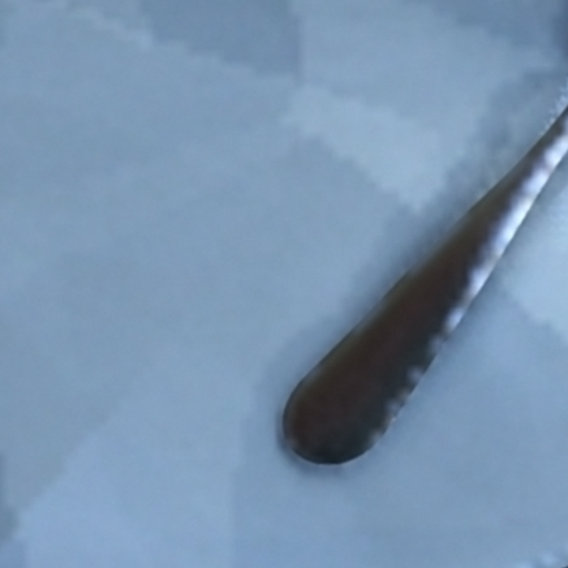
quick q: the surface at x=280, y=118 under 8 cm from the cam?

no

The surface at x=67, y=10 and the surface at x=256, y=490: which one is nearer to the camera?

the surface at x=256, y=490

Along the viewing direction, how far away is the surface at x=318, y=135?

13.0 cm

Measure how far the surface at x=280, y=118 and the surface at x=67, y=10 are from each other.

6.4 cm

